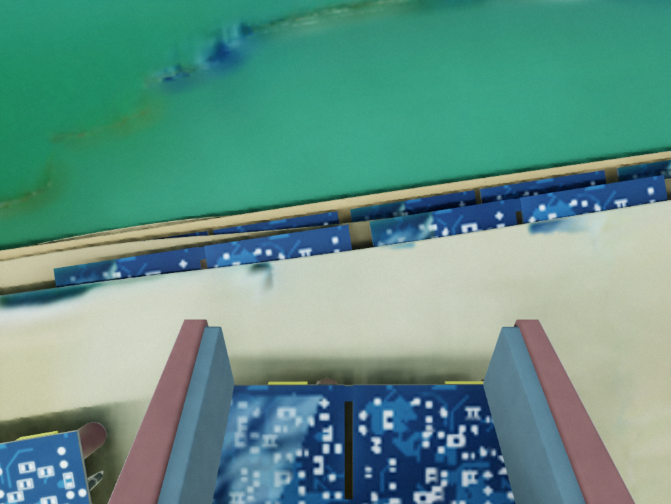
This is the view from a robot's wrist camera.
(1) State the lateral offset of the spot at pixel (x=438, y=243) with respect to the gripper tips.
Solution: Probably 2.7 cm right.
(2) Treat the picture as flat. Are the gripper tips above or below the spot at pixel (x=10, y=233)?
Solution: The gripper tips appear below the spot at pixel (x=10, y=233) in the picture.
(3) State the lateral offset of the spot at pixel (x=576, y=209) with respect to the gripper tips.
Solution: Probably 7.2 cm right.
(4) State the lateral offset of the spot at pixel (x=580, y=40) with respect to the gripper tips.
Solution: Probably 12.2 cm right.
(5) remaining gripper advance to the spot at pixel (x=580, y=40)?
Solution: 19.5 cm forward.
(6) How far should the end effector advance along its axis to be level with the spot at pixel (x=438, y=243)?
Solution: 5.1 cm or so.
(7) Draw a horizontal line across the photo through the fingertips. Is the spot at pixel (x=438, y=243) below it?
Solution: No.
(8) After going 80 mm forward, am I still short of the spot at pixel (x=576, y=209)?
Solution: no
